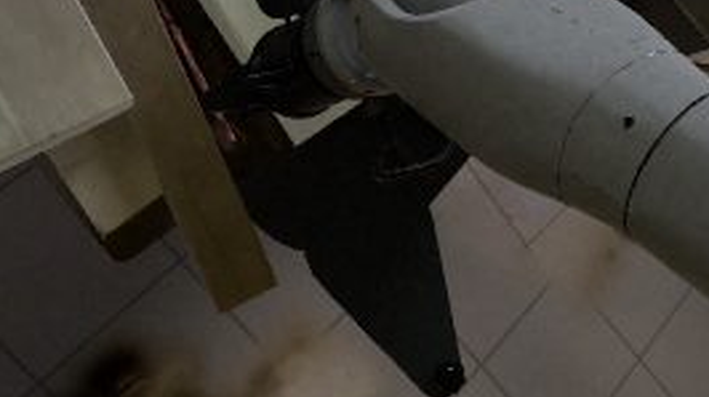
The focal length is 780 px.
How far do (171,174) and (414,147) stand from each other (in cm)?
93.1

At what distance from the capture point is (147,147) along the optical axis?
67.2cm

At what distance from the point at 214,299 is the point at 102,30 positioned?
0.241m

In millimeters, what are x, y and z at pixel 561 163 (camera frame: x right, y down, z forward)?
(94, -16, 347)

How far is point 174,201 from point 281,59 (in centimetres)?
19.0

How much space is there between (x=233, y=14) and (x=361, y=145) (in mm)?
901

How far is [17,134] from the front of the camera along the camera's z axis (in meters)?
0.591

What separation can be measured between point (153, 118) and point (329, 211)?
0.920 meters

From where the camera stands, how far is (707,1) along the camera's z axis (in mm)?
754

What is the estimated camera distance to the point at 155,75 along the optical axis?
67.7cm

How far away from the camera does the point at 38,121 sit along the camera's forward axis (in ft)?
1.954

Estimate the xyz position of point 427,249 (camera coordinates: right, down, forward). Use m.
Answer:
(0.158, 0.102, 1.645)

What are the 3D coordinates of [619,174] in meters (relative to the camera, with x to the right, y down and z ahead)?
(0.114, -0.010, 0.324)

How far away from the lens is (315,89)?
0.539m

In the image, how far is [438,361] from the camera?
1.636m

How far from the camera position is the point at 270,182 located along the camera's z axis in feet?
5.100

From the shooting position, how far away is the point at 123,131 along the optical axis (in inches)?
27.41
